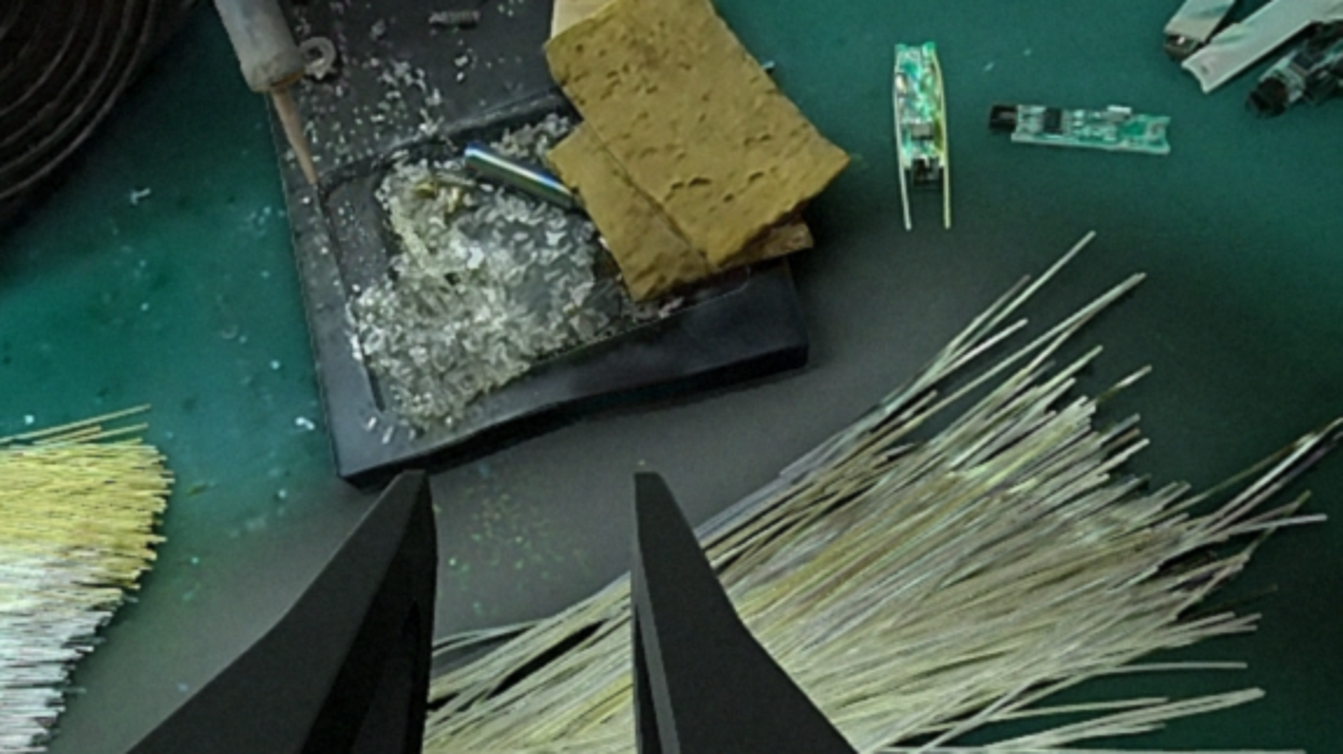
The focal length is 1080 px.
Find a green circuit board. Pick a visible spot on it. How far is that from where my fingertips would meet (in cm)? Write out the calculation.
Where the fingertips would meet: at (532, 508), depth: about 12.9 cm
Green circuit board: at (1026, 122), depth: about 23.2 cm
Ahead = object depth - fingertip depth = 23.2 - 12.9 = 10.3 cm
Right of the fingertips: about 10.0 cm
Down from the fingertips: about -7.5 cm
Straight-line distance = sqrt(ahead^2 + right^2 + down^2) = sqrt(10.3^2 + 10.0^2 + (-7.5)^2) = 16.2 cm
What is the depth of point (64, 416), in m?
0.246
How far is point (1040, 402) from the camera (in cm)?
21.0
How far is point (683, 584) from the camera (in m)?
0.099
